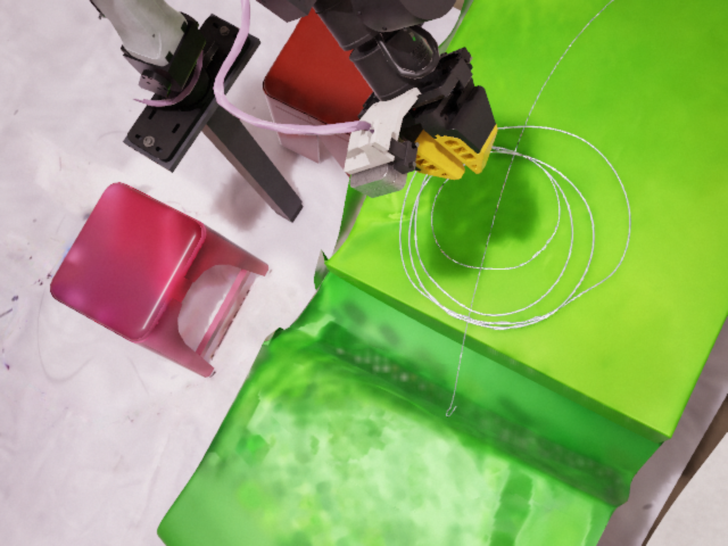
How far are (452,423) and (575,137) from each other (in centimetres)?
37.6

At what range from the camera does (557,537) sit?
90.4cm

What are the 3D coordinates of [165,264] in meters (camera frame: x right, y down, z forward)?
(-0.316, -0.014, 1.337)

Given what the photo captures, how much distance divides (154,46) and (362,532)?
1.916 ft

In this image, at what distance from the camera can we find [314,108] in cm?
135.9

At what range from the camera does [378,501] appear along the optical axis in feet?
3.10

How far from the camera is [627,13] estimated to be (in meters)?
1.04

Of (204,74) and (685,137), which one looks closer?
(685,137)

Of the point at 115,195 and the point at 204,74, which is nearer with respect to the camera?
the point at 204,74

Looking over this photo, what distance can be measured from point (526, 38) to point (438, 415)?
19.08 inches

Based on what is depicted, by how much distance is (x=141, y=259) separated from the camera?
1346mm

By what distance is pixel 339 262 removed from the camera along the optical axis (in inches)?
40.69

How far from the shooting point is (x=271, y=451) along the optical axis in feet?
3.21

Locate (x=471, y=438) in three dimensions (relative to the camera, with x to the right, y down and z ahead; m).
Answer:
(0.122, 0.187, 0.949)

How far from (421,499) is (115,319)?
2.066 feet

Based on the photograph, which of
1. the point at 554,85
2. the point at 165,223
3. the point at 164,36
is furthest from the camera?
the point at 165,223

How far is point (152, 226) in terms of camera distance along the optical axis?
135.7 centimetres
